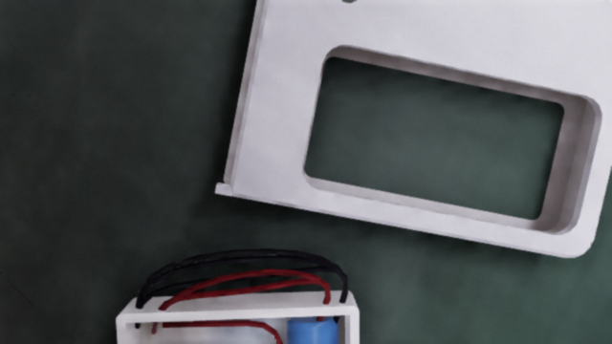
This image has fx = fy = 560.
**Okay, how far behind point (311, 21) does point (245, 207) sit (mm)?**
Something like 23 millimetres.

**Range to point (107, 214) (mm)?**
156 millimetres, roughly.

**Camera-to-point (461, 267) range (mm)?**
Around 161 millimetres.

**Measure how far point (311, 21) and point (409, 316) are from each other. In mm, please.**
~87 millimetres

**Is point (209, 337) more than 200 millimetres from where the picture was taken? Answer yes or no.**
no

**how far away is point (409, 316) from the camera in this shot
In mm, please.**
I'd say 162 millimetres.

**What's the z-distance of point (590, 311) from the camera (mm)?**
164 millimetres from the camera.

